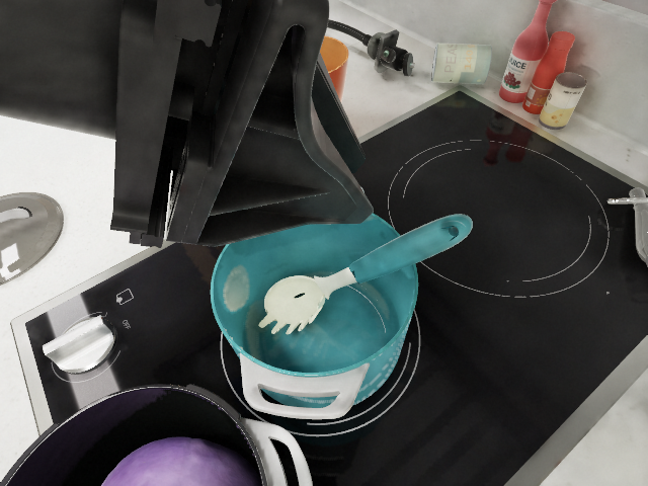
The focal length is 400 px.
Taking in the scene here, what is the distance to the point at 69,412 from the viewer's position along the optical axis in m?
0.263

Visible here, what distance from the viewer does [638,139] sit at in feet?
1.286

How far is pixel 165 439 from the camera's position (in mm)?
202

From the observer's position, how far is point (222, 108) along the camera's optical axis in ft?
0.350

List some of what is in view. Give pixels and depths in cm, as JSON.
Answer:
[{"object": "red bottle", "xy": [531, 50], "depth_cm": 40.1}, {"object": "small container", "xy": [553, 109], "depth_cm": 40.4}, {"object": "red-orange bottle", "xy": [558, 59], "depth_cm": 38.8}, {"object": "teal utensil", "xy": [414, 248], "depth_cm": 20.9}, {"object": "stove knob", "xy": [82, 356], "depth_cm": 27.9}]

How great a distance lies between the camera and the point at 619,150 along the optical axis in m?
0.394

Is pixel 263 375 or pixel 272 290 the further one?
pixel 272 290

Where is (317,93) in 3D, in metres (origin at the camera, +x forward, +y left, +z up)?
(0.155, 0.003, 0.057)

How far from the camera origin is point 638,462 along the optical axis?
0.233m

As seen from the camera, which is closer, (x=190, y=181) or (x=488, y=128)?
(x=190, y=181)

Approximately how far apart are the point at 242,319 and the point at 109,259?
149 millimetres

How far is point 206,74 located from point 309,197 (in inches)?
2.66

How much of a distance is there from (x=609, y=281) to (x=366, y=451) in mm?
218

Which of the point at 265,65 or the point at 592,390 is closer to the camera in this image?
the point at 265,65

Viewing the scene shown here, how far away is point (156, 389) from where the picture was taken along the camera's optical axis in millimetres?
189

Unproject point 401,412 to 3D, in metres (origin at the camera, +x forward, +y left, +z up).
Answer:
(0.252, -0.048, -0.106)

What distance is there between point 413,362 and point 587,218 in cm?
20.2

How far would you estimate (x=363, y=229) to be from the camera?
10.29 inches
